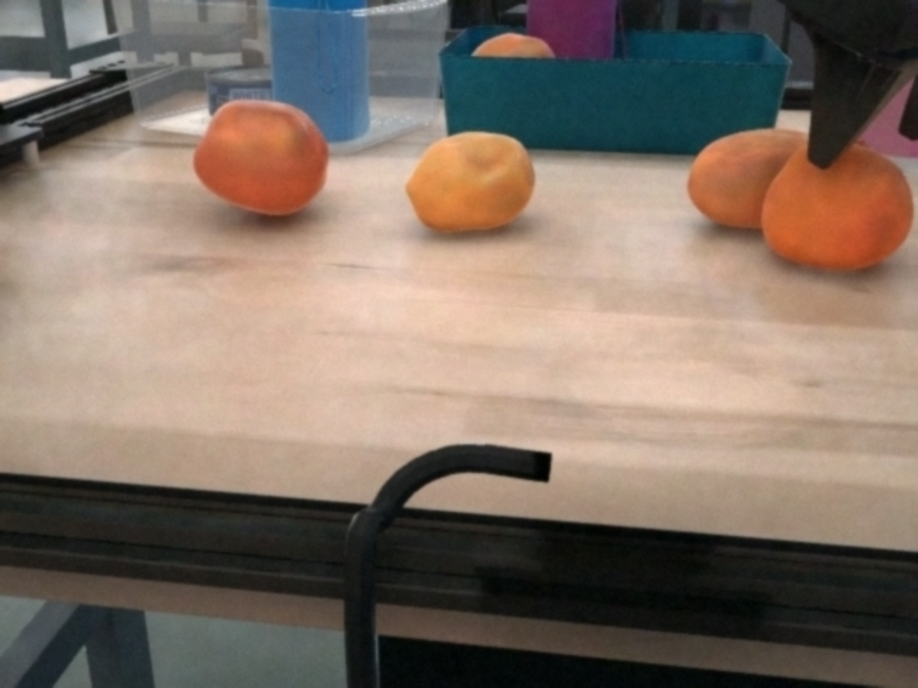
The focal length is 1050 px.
the red orange fruit at (261,141) depth (from camera): 571 mm
the orange fruit at (845,204) z-depth: 510 mm
the red orange fruit at (261,141) width, estimated: 72 mm
required jaw opening for the yellow mango toy at (452,181): 74 mm
